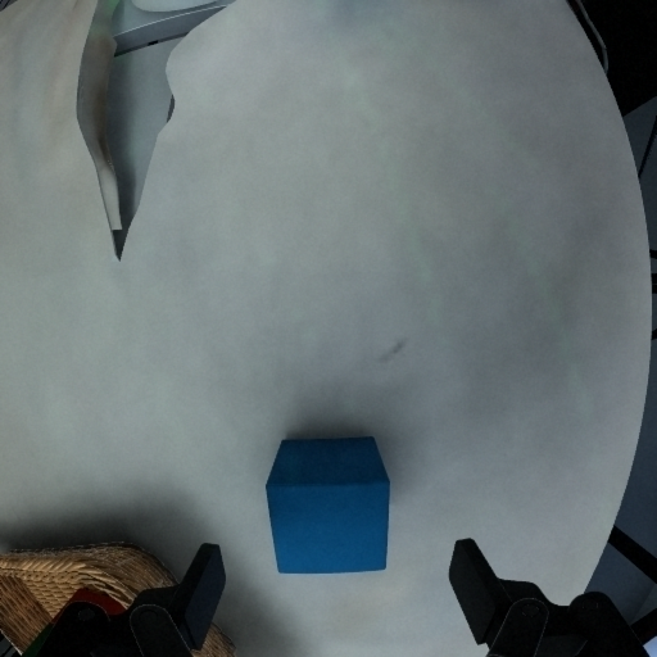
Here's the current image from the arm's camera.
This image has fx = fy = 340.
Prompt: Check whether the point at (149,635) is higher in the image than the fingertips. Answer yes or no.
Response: No

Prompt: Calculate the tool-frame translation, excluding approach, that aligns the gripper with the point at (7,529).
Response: 0.321 m left; 0.115 m down

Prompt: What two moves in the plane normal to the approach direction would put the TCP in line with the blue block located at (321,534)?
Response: 0.006 m left; 0.001 m up

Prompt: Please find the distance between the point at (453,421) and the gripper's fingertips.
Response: Roughly 0.091 m

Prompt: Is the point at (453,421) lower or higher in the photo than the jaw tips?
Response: Higher

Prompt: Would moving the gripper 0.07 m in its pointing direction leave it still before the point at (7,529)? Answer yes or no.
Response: No

